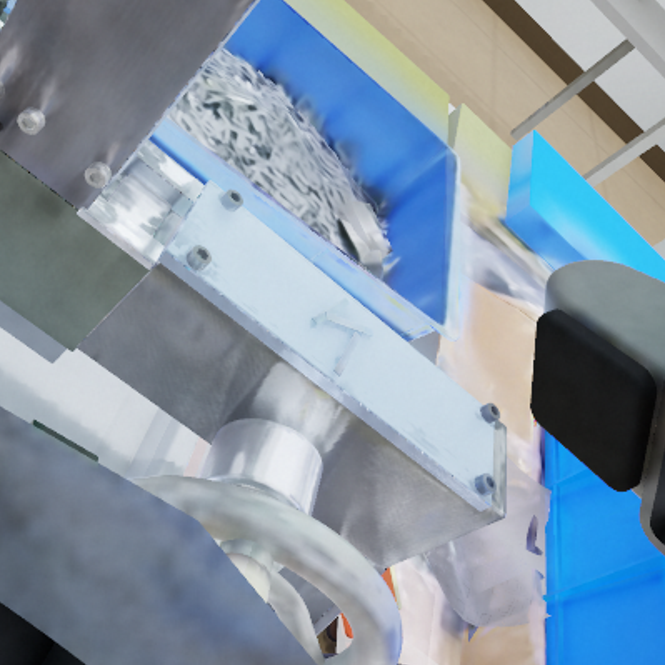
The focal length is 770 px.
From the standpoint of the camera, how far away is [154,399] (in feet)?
0.92

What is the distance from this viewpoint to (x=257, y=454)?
10.35 inches

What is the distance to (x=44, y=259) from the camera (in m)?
0.24

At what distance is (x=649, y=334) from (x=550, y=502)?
1.383ft

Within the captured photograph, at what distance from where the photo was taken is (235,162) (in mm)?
501

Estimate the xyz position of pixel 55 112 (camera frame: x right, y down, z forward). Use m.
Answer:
(-0.078, -0.062, 0.207)

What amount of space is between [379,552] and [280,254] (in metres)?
0.13

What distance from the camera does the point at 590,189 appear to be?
0.87m

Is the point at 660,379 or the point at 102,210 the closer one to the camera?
the point at 660,379

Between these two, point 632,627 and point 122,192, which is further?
point 632,627

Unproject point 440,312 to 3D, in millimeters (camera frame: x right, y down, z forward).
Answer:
(69, -14, 499)

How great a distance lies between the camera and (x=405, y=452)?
0.27 metres

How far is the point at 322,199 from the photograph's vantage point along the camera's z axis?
1.827ft

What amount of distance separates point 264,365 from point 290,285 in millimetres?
30

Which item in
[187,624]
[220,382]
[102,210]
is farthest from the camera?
[220,382]

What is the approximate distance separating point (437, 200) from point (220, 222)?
36.4cm

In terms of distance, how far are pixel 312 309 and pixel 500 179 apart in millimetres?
577

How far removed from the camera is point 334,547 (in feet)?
0.69

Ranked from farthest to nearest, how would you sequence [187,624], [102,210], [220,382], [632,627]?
[632,627] > [220,382] > [102,210] > [187,624]

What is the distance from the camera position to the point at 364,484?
28.7cm

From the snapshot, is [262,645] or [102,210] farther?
[102,210]

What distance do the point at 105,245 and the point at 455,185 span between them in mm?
421

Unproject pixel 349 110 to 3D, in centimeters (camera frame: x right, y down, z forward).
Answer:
(1.4, -18.3, 62.5)
